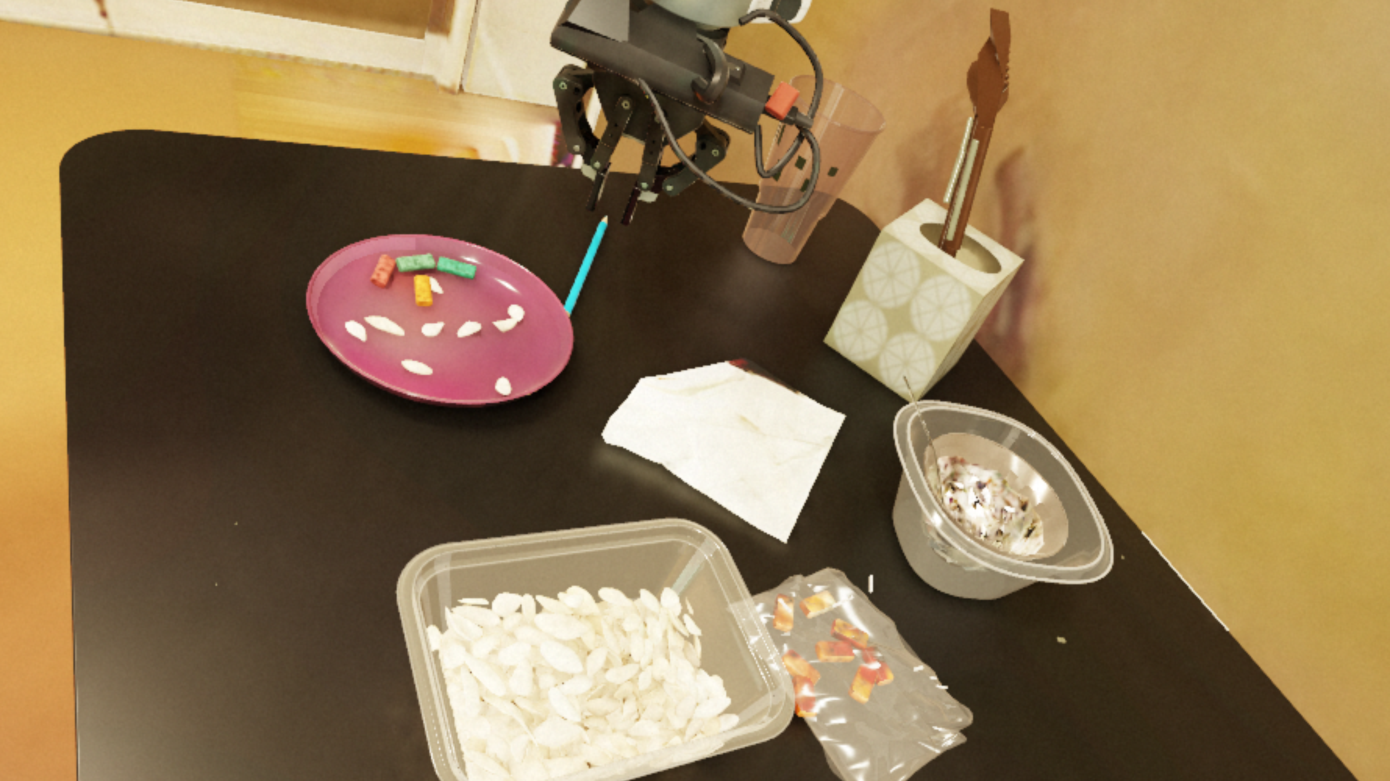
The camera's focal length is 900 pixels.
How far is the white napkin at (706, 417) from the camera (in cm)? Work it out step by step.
True span ≈ 15.8 cm
Edge pixels: (640, 380), (815, 478)
Apparent span = √((815 - 640)² + (478 - 380)²) = 201 px
Depth = focal length × true span / apparent span = 900 × 15.8 / 201 = 70.7 cm
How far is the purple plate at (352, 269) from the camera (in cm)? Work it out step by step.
True span ≈ 18.9 cm
Edge pixels: (308, 288), (571, 354)
Apparent span = √((571 - 308)² + (354 - 288)²) = 271 px
Depth = focal length × true span / apparent span = 900 × 18.9 / 271 = 62.8 cm
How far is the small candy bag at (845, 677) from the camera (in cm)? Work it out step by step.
True span ≈ 13.9 cm
Edge pixels: (769, 590), (922, 765)
Apparent span = √((922 - 769)² + (765 - 590)²) = 232 px
Depth = focal length × true span / apparent span = 900 × 13.9 / 232 = 53.9 cm
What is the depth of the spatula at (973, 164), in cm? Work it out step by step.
True span ≈ 19.5 cm
Edge pixels: (959, 249), (1001, 11)
Apparent span = √((1001 - 959)² + (249 - 11)²) = 242 px
Depth = focal length × true span / apparent span = 900 × 19.5 / 242 = 72.5 cm
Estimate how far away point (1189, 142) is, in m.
0.783
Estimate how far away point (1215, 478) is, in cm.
78.3
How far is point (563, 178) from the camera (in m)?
0.904
